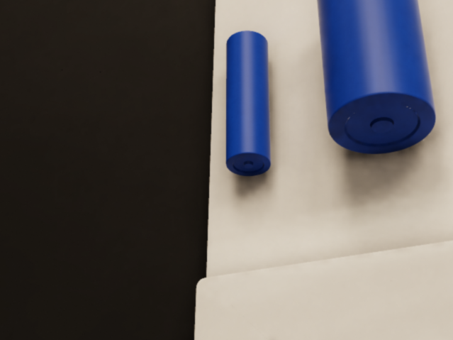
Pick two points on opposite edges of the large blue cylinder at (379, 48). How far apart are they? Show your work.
True size: about 3.2 cm
Opposite edges: (322, 54), (425, 45)
Size in the image = sqrt((425 - 322)^2 + (54 - 45)^2) = 103 px
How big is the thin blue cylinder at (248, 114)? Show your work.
True size: about 5.1 cm
Opposite edges: (248, 30), (248, 175)
Size in the image = 175 - 30 = 145 px
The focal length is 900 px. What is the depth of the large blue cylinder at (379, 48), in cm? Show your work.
Distance from the camera = focal length * true size / size in the image = 900 * 3.2 / 103 = 28.0 cm
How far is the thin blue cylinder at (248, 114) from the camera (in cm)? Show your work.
Distance from the camera = focal length * true size / size in the image = 900 * 5.1 / 145 = 31.7 cm
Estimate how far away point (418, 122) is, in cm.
27.1
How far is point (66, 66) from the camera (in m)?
0.35
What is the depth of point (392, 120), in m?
0.27
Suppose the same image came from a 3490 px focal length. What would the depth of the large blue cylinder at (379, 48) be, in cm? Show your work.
Distance from the camera = focal length * true size / size in the image = 3490 * 3.2 / 103 = 108.4 cm
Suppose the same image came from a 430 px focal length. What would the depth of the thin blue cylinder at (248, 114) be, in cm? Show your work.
Distance from the camera = focal length * true size / size in the image = 430 * 5.1 / 145 = 15.1 cm
